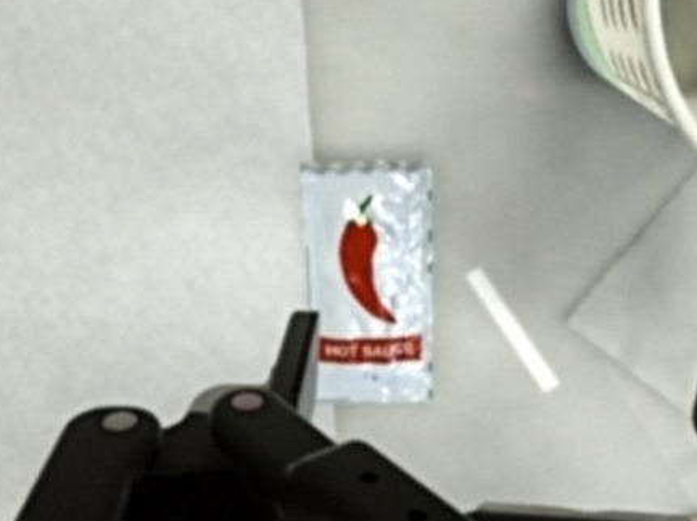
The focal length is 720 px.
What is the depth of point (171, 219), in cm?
24.7
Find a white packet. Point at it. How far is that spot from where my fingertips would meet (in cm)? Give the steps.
Where the fingertips would meet: at (503, 342), depth ≈ 17.3 cm
White packet: at (359, 288), depth ≈ 25.1 cm
Ahead = object depth - fingertip depth = 25.1 - 17.3 = 7.8 cm
Right of the fingertips ≈ -3.6 cm
Down from the fingertips ≈ -1.1 cm
Distance = sqrt(ahead^2 + right^2 + down^2) = sqrt(7.8^2 + (-3.6)^2 + (-1.1)^2) = 8.7 cm
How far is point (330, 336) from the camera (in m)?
0.257
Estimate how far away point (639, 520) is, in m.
0.099
